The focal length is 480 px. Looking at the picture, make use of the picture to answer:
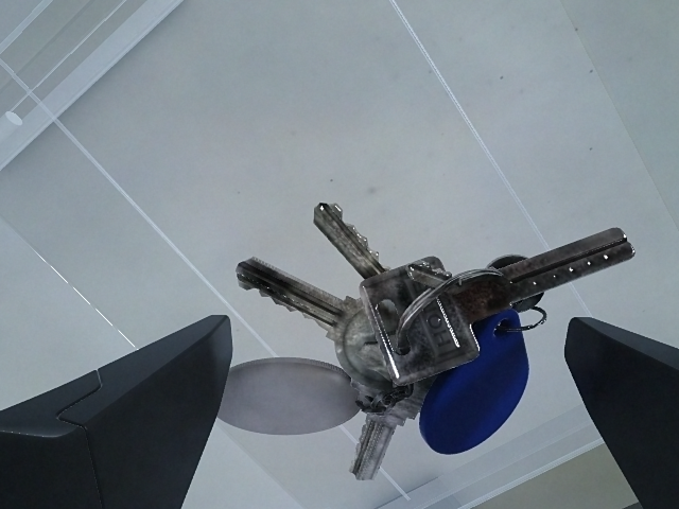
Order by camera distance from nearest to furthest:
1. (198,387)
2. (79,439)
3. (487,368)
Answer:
(79,439), (198,387), (487,368)

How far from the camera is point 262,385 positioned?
12.2cm

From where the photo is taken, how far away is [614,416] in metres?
0.089

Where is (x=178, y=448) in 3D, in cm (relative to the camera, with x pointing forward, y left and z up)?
(8.2, 2.8, -3.3)

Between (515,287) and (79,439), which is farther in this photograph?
(515,287)

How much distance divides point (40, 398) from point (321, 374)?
2.59 inches

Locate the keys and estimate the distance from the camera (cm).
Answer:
(392, 335), 11.0 cm

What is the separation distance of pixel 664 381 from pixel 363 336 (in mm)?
59

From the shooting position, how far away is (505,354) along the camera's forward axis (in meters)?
0.110

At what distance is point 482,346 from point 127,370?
2.79 inches

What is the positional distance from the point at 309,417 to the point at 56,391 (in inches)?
2.75

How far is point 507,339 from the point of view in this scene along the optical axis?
0.355 ft

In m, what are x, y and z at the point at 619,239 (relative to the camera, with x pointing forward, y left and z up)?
(0.105, -0.062, 0.003)

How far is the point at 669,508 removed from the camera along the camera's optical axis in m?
0.077

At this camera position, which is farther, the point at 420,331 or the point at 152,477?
the point at 420,331

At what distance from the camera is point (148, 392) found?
0.072m

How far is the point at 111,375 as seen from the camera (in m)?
0.073

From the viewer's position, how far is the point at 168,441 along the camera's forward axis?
78mm
